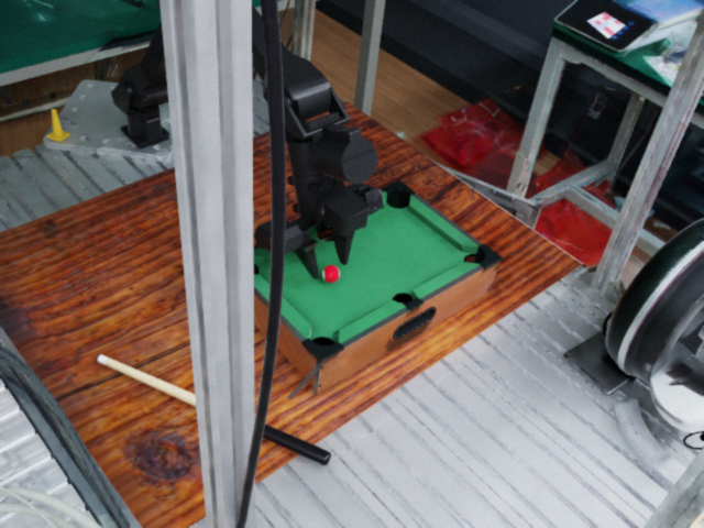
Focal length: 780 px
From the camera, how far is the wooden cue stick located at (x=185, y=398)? It's about 99.2 centimetres away.
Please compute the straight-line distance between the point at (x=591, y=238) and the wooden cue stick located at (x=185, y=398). 176.4 centimetres
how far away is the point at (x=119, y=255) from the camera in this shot Roughly 119.0 centimetres.
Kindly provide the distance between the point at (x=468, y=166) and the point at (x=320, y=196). That's roughly 183.7 centimetres.
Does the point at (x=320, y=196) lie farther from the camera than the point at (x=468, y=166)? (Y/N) N
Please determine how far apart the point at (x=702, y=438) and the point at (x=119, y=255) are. Straight line: 85.2 centimetres.
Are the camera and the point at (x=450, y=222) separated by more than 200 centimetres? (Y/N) N
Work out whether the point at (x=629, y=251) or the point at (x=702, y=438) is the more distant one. I'd go with the point at (x=629, y=251).
